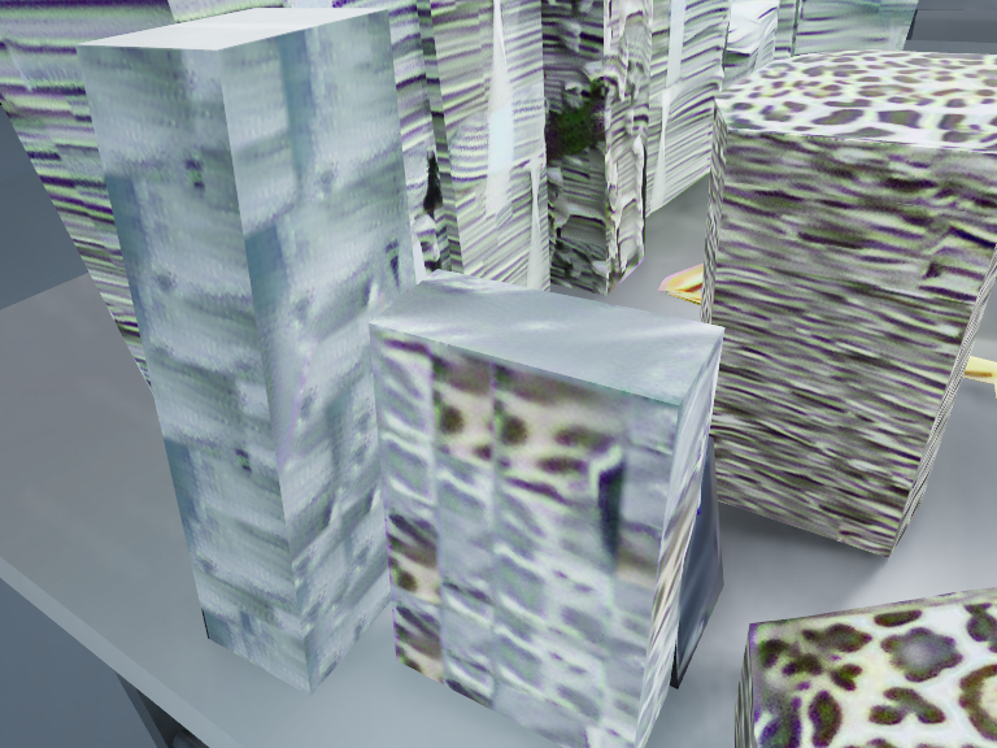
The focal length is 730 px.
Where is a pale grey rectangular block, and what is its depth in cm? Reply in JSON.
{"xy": [501, 579], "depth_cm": 31.6}
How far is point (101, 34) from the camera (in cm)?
33.2
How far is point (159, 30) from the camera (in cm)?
28.9
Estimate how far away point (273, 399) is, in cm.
29.7
